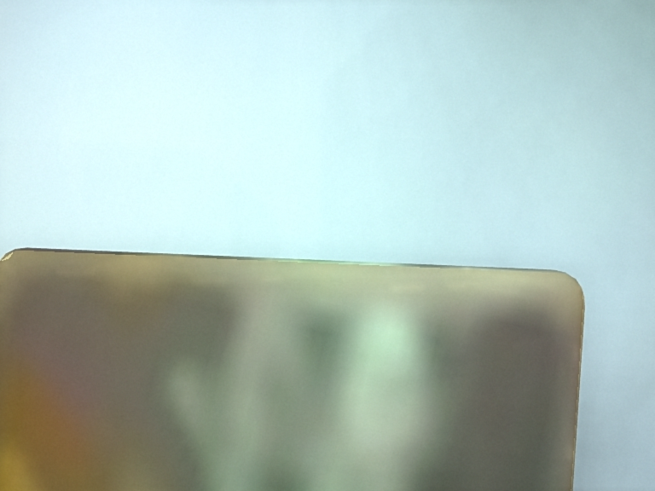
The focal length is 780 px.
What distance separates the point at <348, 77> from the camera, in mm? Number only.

148

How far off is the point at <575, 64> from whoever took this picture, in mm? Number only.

148

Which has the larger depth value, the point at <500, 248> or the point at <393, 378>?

point at <500, 248>

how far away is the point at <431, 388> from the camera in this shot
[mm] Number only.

81

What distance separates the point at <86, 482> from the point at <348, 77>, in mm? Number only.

93

